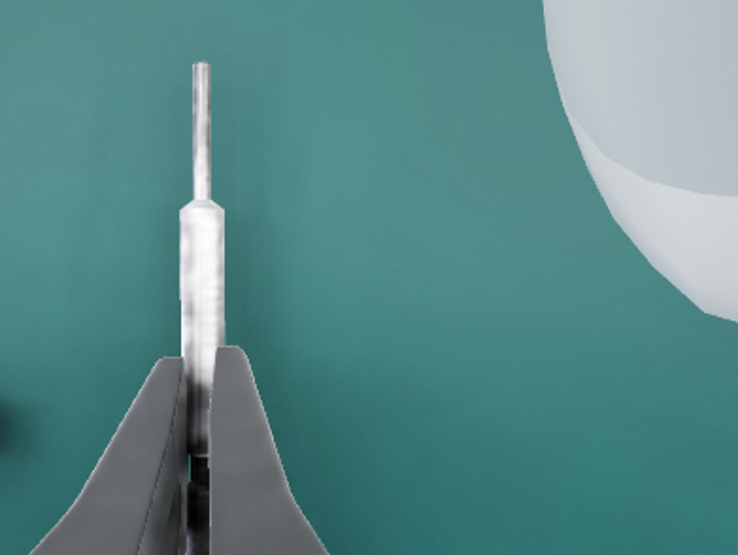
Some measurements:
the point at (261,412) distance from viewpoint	11.2cm
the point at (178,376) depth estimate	12.3cm
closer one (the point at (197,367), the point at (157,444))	the point at (157,444)
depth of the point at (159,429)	11.1cm
